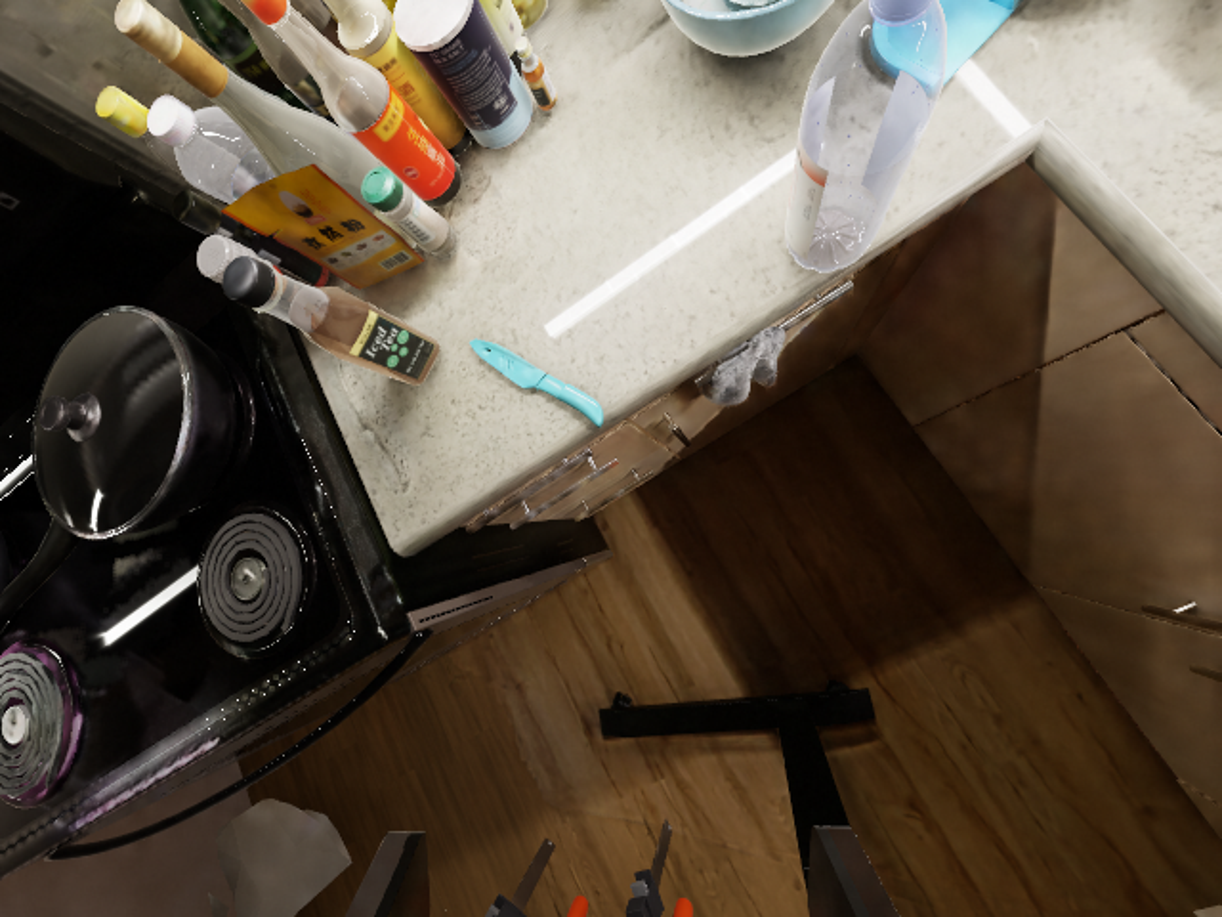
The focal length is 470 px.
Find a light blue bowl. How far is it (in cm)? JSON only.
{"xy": [736, 39], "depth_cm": 44.4}
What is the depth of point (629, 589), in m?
1.340
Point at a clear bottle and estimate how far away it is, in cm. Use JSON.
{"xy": [867, 96], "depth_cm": 27.2}
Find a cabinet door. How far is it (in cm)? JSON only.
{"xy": [1135, 505], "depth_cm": 61.5}
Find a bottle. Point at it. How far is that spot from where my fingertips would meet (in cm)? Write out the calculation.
Where the fingertips would meet: at (619, 825), depth ~ 10.7 cm
Bottle: at (377, 132), depth ~ 48.1 cm
Ahead = object depth - fingertip depth = 48.1 - 10.7 = 37.4 cm
Right of the fingertips ~ -24.1 cm
Down from the fingertips ~ -41.6 cm
Distance = sqrt(ahead**2 + right**2 + down**2) = sqrt(37.4**2 + (-24.1)**2 + (-41.6)**2) = 60.9 cm
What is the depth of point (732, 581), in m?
1.267
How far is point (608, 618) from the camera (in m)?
1.349
